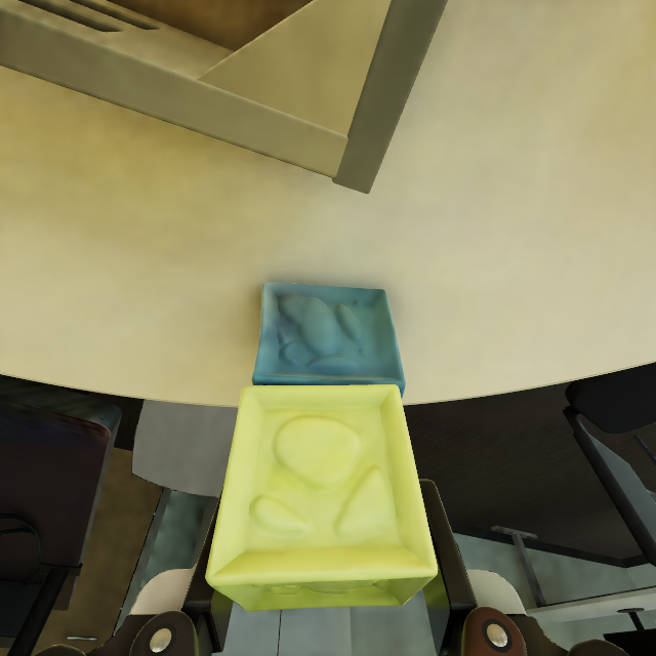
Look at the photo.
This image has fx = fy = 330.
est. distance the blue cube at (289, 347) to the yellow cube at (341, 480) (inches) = 2.1
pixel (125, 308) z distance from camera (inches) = 6.5
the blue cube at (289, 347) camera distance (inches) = 5.1
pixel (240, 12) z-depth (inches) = 3.5
